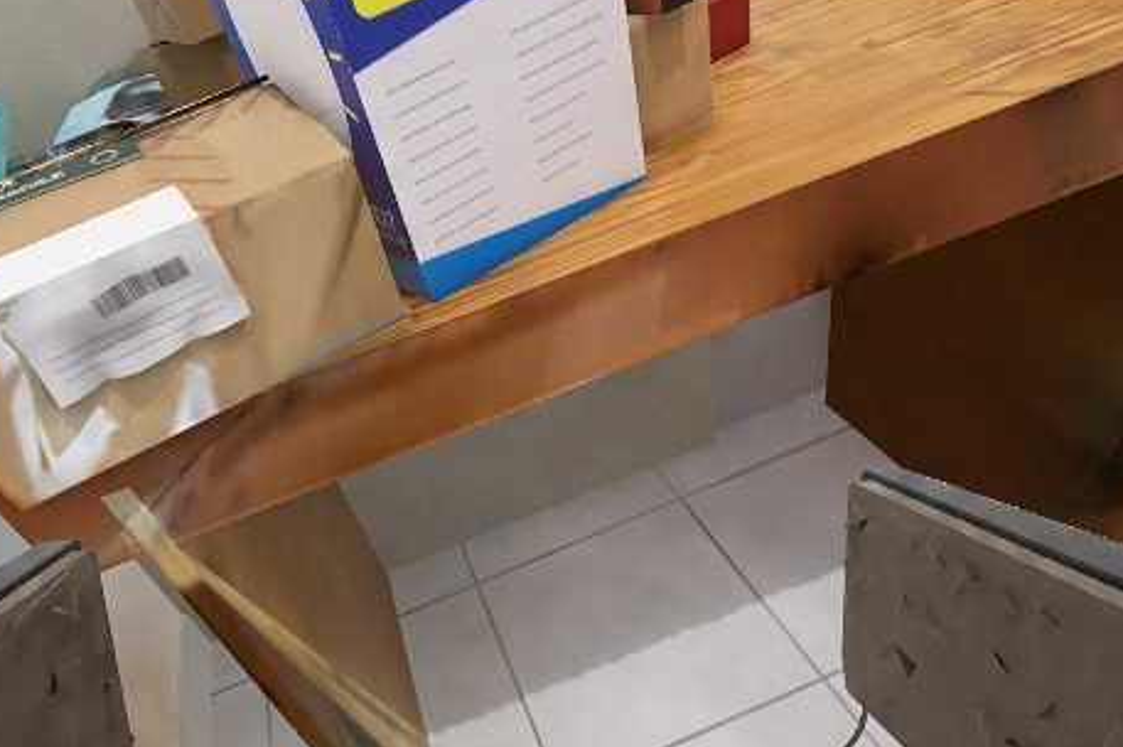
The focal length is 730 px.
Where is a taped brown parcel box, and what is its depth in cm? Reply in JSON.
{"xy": [40, 332], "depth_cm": 34.3}
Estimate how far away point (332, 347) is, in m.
0.426
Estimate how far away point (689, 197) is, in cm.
46.4
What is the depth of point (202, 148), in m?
0.404
